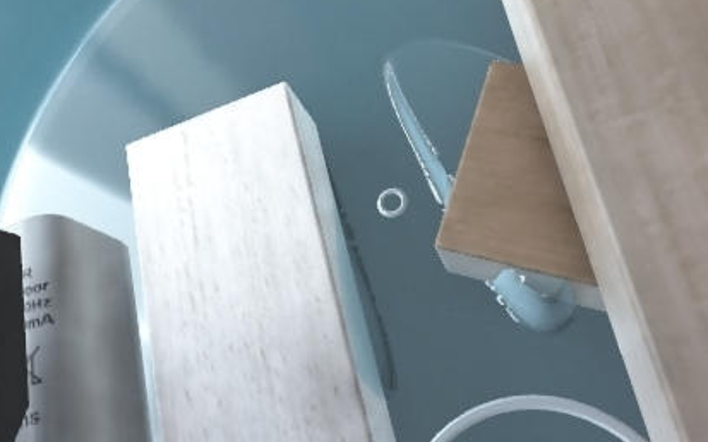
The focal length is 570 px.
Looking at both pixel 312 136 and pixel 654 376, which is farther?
pixel 312 136

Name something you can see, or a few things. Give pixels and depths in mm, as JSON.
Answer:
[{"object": "brown wooden block", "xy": [511, 216], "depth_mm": 75}]

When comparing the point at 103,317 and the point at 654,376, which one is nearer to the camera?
the point at 654,376

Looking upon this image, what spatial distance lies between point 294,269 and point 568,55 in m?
0.044

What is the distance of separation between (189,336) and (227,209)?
20 millimetres

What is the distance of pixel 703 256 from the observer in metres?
0.053

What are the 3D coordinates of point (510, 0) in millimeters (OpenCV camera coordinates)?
(21, -29, 78)

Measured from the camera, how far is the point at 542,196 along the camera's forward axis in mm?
74

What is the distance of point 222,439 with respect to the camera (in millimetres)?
75

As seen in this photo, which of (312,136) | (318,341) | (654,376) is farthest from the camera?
(312,136)

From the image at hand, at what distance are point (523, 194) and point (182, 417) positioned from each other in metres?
0.056

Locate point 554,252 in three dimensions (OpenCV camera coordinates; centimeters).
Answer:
(2.5, 0.4, 7.1)

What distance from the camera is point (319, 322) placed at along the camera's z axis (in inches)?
3.03

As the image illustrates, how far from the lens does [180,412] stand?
7.8cm

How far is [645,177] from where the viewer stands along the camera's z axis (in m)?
0.057

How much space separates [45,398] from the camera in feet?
0.253

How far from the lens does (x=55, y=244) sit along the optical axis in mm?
88

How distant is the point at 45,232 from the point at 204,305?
2.8 cm
